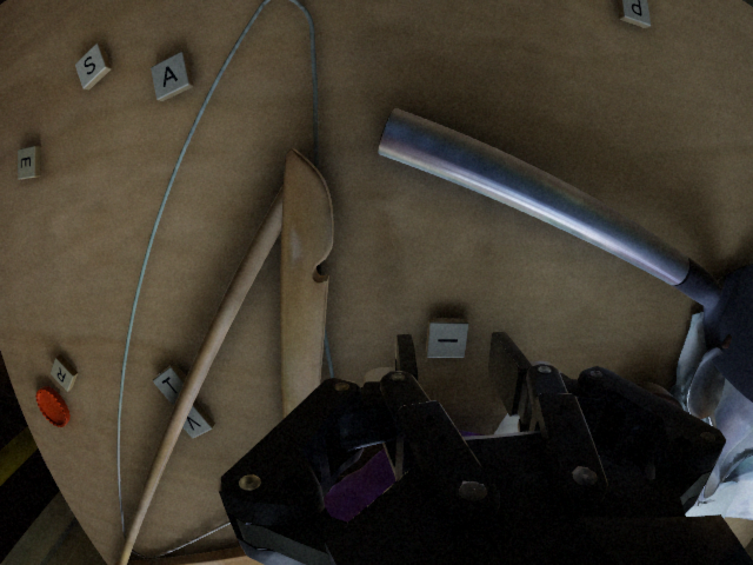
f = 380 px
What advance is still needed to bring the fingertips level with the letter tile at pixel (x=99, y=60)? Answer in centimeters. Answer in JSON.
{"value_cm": 0.8}

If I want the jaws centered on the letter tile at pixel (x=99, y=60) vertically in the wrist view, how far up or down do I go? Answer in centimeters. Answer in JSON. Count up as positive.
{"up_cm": 15.0}

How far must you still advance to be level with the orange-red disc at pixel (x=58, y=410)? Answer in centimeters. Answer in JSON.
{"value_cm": 1.0}

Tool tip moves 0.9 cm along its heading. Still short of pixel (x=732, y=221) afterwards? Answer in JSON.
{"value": true}

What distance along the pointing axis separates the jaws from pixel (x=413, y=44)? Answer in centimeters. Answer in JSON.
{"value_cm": 1.7}

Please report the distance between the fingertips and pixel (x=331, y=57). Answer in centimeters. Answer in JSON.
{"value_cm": 14.4}

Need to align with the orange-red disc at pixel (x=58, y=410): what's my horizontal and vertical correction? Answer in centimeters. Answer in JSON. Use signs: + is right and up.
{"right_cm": -26.5, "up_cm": -6.7}

